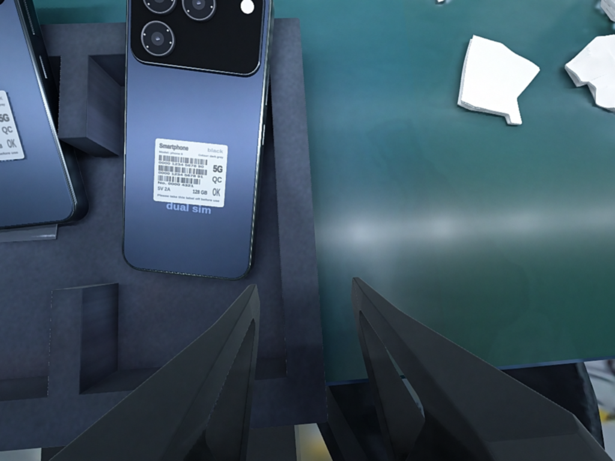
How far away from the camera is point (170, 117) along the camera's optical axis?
0.429 feet

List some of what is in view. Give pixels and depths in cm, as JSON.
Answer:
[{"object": "flat white fragment", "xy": [502, 79], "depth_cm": 17.0}]

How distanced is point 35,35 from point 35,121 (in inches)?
1.75

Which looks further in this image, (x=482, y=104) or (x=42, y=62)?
(x=482, y=104)

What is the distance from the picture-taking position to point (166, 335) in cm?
14.3

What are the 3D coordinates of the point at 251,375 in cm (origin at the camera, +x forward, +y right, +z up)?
(9.2, -2.2, -5.6)

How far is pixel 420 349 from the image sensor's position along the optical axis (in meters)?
0.059

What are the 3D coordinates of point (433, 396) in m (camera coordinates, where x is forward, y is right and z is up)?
(0.050, 0.026, -0.035)

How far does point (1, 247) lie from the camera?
145 millimetres

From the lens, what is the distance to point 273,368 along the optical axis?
0.130m

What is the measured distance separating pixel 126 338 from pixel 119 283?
0.033 metres

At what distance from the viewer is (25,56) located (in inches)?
4.93

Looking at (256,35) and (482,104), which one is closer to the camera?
(256,35)

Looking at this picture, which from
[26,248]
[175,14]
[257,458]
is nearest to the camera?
[175,14]

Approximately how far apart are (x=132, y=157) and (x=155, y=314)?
0.304 ft

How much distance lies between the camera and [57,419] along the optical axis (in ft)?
0.373

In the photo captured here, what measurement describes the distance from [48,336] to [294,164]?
0.177 m

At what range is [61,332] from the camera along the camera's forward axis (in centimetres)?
11.8
